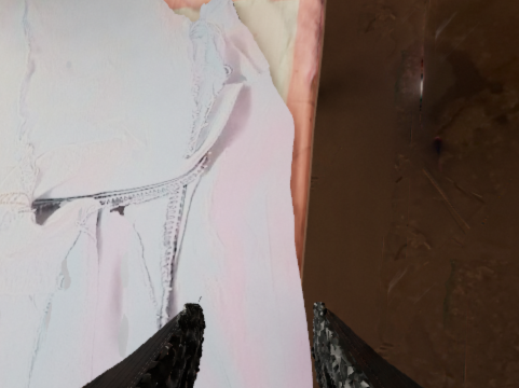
can u tell if the spot at pixel (222, 49) is left or right of gripper
Reply in plain English. Answer: Left!
What 3D move, in the hand's own frame, puts the fingertips on the spot at pixel (90, 122)? No need to be exact. Reply in plain English. Answer: Estimate: 12 centimeters to the left, 6 centimeters up and 13 centimeters forward.
Give the along-axis distance from the fingertip plane to the spot at pixel (222, 49). No need to be exact. Reply in plain English. Answer: It's 13 centimeters.
The spot at pixel (222, 49) relative to the end effector axis, up/down, as seen from the wrist camera? No need to be exact. Reply in plain English. Answer: You need 10 centimeters up.
